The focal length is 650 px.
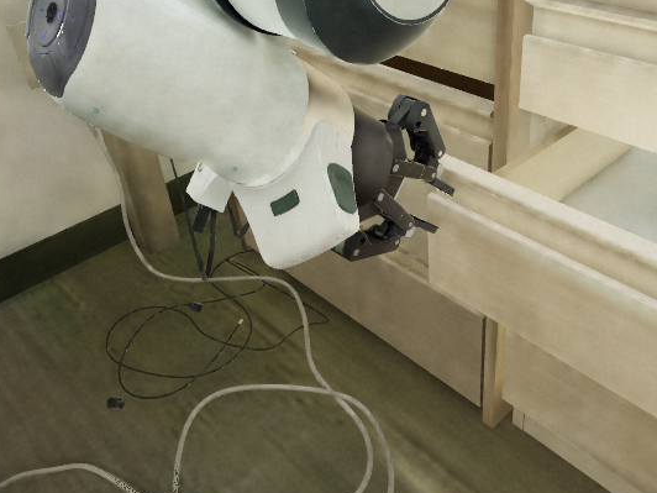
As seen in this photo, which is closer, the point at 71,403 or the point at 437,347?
the point at 437,347

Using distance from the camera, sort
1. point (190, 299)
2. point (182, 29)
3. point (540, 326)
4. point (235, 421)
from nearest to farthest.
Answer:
point (182, 29)
point (540, 326)
point (235, 421)
point (190, 299)

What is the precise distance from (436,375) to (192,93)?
77.5 centimetres

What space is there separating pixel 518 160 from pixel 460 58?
144 mm

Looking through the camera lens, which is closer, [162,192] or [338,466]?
[338,466]

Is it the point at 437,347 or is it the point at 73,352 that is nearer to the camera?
the point at 437,347

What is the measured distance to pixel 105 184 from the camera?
4.468 ft

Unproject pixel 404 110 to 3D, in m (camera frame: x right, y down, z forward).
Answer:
(0.058, -0.104, 0.492)

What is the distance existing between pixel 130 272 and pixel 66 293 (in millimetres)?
122

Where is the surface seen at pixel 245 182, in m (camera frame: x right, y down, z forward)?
(-0.049, -0.038, 0.392)

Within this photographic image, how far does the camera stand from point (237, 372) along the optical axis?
110.0cm

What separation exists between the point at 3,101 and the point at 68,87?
0.99m

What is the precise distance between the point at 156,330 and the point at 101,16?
972mm

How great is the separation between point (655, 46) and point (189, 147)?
0.40m

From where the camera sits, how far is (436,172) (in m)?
0.53

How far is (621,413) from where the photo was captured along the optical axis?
0.73 m

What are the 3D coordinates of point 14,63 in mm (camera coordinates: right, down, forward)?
(-540, -316, 1158)

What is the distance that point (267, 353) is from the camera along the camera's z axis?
1127mm

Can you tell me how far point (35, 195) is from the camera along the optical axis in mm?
1277

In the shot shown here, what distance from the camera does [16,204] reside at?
1.26 m

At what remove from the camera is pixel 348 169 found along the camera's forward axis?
398 mm

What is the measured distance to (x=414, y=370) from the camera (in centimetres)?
106.3

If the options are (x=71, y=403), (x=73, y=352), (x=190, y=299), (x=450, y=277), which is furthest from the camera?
(x=190, y=299)
